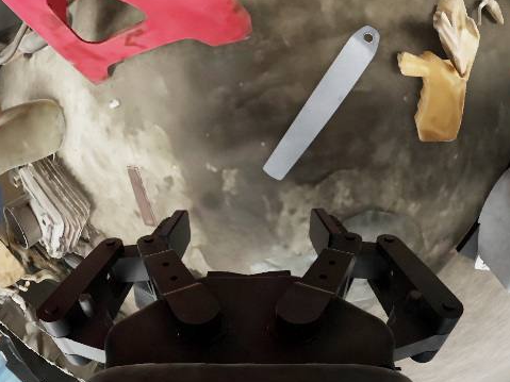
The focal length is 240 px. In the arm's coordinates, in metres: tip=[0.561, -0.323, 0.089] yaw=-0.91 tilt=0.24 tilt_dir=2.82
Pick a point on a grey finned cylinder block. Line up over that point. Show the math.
Grey finned cylinder block: at (61, 201)
Where the gripper would land: (267, 173)
Offset right in the image ≈ -0.284 m
Offset up in the image ≈ -0.049 m
Image right, in the arm's axes = (cos(yaw), sin(yaw)) = (cos(-0.91), sin(-0.91)) = (0.614, -0.790)
Image up, in the arm's axes = (-sin(yaw), cos(yaw)) = (0.790, 0.614)
Move = offset right × image right + offset up × image up = -0.284 × (0.614, -0.790) + (-0.049) × (0.790, 0.614) = (-0.213, 0.194) m
Target = tip + move = (0.561, -0.323) + (-0.213, 0.194) = (0.348, -0.129) m
Length of the move = √((-0.213)² + 0.194²) = 0.288 m
Lined up before moving (within 0.02 m)? 0.288 ≥ 0.02, so no
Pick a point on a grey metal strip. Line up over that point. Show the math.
Grey metal strip: at (283, 153)
Where the gripper would land: (267, 173)
Offset right in the image ≈ 0.015 m
Offset up in the image ≈ 0.021 m
Image right, in the arm's axes = (cos(yaw), sin(yaw)) = (cos(-0.91), sin(-0.91)) = (0.614, -0.790)
Image up, in the arm's axes = (-sin(yaw), cos(yaw)) = (0.790, 0.614)
Move = offset right × image right + offset up × image up = 0.015 × (0.614, -0.790) + 0.021 × (0.790, 0.614) = (0.026, 0.001) m
Target = tip + move = (0.561, -0.323) + (0.026, 0.001) = (0.587, -0.322) m
Length of the move = √(0.026² + 0.001²) = 0.026 m
Lined up before moving (within 0.02 m)? 0.026 ≥ 0.02, so no
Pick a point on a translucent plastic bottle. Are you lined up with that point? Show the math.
Translucent plastic bottle: at (35, 120)
Where the gripper would land: (267, 173)
Offset right in the image ≈ -0.287 m
Offset up in the image ≈ 0.070 m
Image right, in the arm's axes = (cos(yaw), sin(yaw)) = (cos(-0.91), sin(-0.91)) = (0.614, -0.790)
Image up, in the arm's axes = (-sin(yaw), cos(yaw)) = (0.790, 0.614)
Move = offset right × image right + offset up × image up = -0.287 × (0.614, -0.790) + 0.070 × (0.790, 0.614) = (-0.121, 0.270) m
Target = tip + move = (0.561, -0.323) + (-0.121, 0.270) = (0.440, -0.053) m
Length of the move = √((-0.121)² + 0.270²) = 0.296 m
Lined up (within 0.02 m)? 0.296 ≥ 0.02, so no
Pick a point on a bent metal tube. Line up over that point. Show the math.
Bent metal tube: at (17, 39)
Where the gripper would land: (267, 173)
Offset right in the image ≈ -0.232 m
Offset up in the image ≈ 0.160 m
Image right, in the arm's axes = (cos(yaw), sin(yaw)) = (cos(-0.91), sin(-0.91)) = (0.614, -0.790)
Image up, in the arm's axes = (-sin(yaw), cos(yaw)) = (0.790, 0.614)
Move = offset right × image right + offset up × image up = -0.232 × (0.614, -0.790) + 0.160 × (0.790, 0.614) = (-0.016, 0.282) m
Target = tip + move = (0.561, -0.323) + (-0.016, 0.282) = (0.545, -0.041) m
Length of the move = √((-0.016)² + 0.282²) = 0.282 m
Lined up before moving (within 0.02 m)? 0.282 ≥ 0.02, so no
